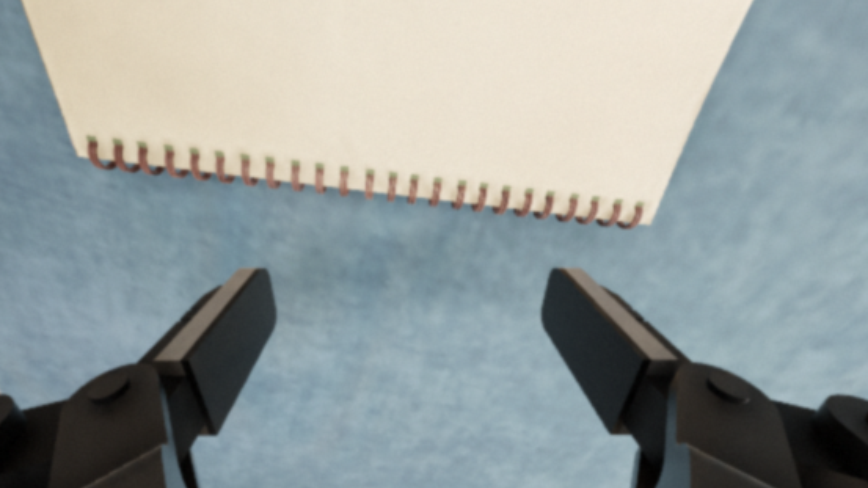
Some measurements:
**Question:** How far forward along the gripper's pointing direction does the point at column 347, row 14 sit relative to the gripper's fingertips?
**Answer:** 2.1 cm ahead.

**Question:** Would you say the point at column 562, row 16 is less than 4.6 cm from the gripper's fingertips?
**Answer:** no

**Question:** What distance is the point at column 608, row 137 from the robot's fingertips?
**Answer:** It measures 8.3 cm.

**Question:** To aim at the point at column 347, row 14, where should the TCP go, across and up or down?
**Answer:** Roughly 1.8 cm left and 7.8 cm up.

